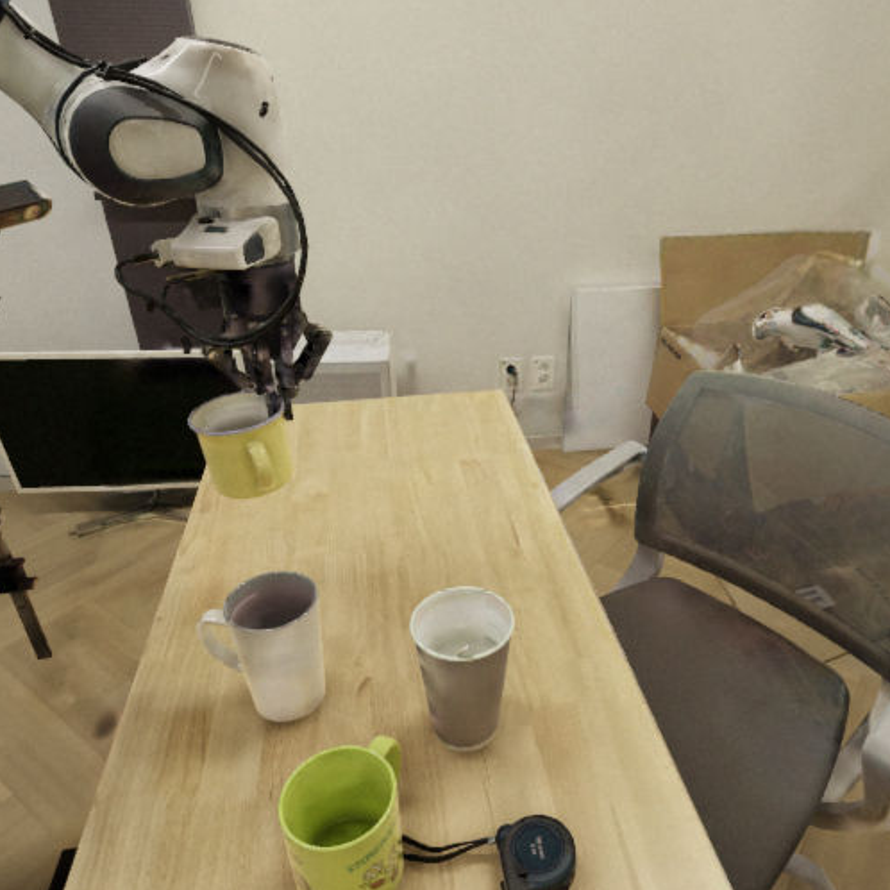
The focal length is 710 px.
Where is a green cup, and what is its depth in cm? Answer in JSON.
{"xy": [363, 846], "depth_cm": 49.9}
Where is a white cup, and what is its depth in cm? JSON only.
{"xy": [277, 651], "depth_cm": 64.0}
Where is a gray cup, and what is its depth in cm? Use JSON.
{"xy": [461, 719], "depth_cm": 63.8}
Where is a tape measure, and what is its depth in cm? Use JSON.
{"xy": [529, 858], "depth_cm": 54.8}
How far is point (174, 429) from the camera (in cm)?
201.4
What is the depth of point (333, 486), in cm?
106.6
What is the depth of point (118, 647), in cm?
168.8
